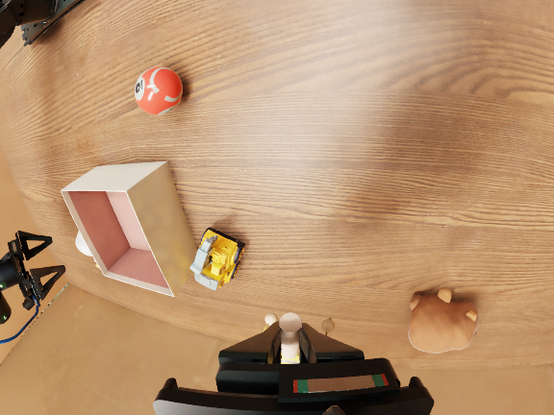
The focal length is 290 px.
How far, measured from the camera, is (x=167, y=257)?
406 mm

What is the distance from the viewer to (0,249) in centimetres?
60.6

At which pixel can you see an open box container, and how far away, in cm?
(129, 207), 48.3 cm

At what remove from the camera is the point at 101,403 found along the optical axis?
1.579ft

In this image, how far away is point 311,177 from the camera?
342mm

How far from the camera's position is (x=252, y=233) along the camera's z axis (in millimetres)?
421

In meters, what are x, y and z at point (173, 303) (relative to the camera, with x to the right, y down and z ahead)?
(-0.244, 0.223, 0.624)

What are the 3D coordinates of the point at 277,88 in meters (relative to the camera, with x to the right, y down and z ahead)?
(0.000, -0.129, 0.297)

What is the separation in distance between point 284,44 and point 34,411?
38.09 inches

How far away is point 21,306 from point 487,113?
123.7 cm

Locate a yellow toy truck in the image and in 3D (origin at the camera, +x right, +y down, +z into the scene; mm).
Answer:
(225, 259), at (-71, 72, 388)

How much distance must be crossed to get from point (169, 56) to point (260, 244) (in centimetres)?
29.2

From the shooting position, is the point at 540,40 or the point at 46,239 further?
the point at 46,239

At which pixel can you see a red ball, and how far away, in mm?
(162, 85), 284 mm

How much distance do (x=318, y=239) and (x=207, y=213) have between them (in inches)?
6.74

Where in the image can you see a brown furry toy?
[447, 330]

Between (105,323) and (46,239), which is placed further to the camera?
(105,323)

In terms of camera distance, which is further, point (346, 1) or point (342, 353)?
point (346, 1)

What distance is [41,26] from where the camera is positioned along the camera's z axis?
298mm

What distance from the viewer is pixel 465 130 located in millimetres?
250

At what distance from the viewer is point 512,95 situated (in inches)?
8.30
